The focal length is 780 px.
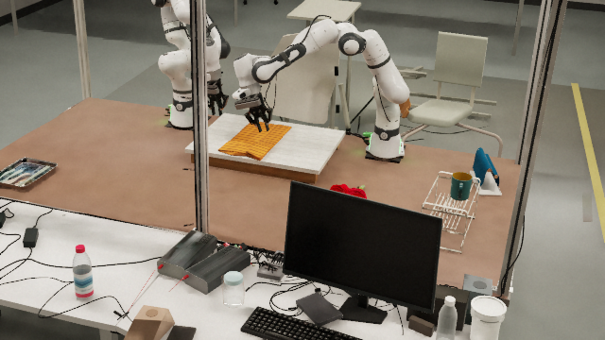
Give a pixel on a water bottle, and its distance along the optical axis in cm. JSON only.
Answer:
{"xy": [82, 287], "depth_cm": 261.6}

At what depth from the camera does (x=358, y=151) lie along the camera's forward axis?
12.463ft

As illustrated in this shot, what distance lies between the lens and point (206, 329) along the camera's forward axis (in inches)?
99.15

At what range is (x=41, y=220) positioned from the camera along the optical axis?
10.192ft

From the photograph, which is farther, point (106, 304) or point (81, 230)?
point (81, 230)

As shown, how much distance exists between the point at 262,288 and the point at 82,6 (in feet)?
7.253

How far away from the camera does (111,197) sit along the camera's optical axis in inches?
129.58

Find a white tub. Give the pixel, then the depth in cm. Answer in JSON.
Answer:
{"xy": [482, 320], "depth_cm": 243.4}

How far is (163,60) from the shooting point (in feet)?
12.435

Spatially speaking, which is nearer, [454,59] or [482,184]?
[482,184]

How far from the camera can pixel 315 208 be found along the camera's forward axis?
8.089ft

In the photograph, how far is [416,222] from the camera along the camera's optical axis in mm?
2322

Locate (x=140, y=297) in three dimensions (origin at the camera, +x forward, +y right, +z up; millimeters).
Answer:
(2660, -554, -438)

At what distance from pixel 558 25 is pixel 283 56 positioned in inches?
52.96

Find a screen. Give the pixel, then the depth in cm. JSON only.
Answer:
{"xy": [358, 248], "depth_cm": 242.6}

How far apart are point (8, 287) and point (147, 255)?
0.498m

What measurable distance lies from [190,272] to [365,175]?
1.144m

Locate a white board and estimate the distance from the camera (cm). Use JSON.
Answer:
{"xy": [309, 158], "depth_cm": 352.4}

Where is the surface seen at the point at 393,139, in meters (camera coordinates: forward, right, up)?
(3.668, 0.430, 0.145)

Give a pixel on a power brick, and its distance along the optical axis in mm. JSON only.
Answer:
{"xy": [26, 243], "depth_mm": 2909}

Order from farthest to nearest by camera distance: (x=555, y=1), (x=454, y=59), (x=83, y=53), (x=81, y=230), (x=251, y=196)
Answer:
(x=454, y=59) > (x=83, y=53) > (x=251, y=196) > (x=81, y=230) > (x=555, y=1)

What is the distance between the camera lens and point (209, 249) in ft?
9.487
